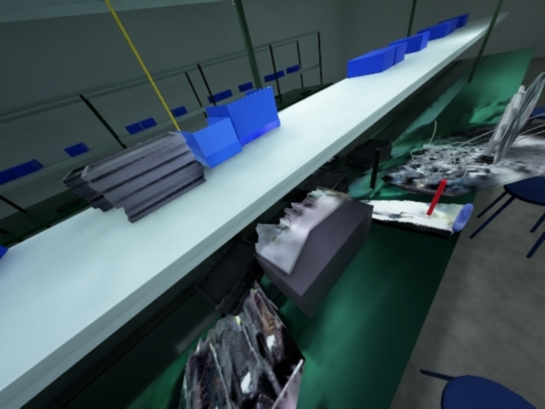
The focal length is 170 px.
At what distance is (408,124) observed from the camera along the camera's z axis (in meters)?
1.491

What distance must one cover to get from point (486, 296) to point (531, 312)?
0.172 m

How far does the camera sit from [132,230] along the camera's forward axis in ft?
1.535

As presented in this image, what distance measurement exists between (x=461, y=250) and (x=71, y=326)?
2104 mm

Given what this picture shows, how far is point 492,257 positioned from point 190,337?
2026 millimetres

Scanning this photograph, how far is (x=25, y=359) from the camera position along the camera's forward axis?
261 millimetres

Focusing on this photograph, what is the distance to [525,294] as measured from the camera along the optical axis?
1.035 m

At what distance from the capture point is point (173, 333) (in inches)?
26.12

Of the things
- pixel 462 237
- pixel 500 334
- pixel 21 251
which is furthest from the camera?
pixel 462 237

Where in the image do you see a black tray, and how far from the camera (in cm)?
(215, 291), 62.2 cm

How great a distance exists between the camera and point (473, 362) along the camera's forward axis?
35.11 inches

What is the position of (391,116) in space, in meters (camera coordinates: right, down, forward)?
(1.237, -0.917, 1.728)

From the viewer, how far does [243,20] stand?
82.7cm

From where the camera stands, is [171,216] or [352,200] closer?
[171,216]

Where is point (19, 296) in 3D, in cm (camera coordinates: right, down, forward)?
(-57.4, 20.9, 37.6)

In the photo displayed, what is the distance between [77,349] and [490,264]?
6.943 feet

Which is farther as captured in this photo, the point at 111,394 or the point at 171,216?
the point at 111,394

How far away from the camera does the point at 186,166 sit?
54.0 centimetres
